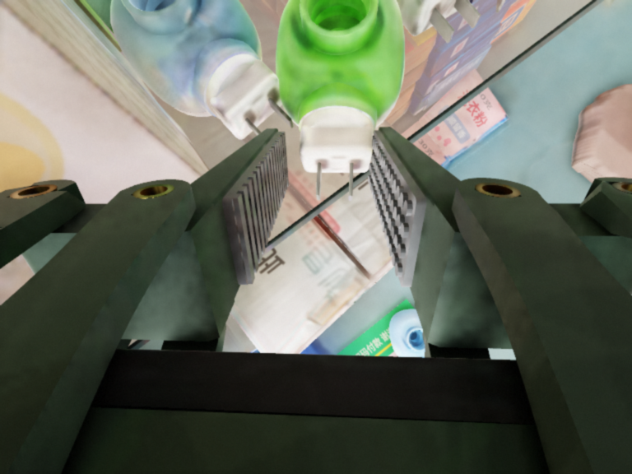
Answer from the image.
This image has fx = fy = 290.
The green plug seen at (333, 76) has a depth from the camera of 0.104 metres.
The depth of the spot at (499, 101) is 0.429 metres.
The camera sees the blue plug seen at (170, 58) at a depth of 0.110 metres.
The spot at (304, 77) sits 0.106 metres from the camera.
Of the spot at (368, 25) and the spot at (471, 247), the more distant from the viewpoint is the spot at (368, 25).
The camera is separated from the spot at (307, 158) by 0.111 metres.
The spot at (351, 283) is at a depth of 0.221 metres.
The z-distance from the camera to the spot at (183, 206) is 0.043 metres.
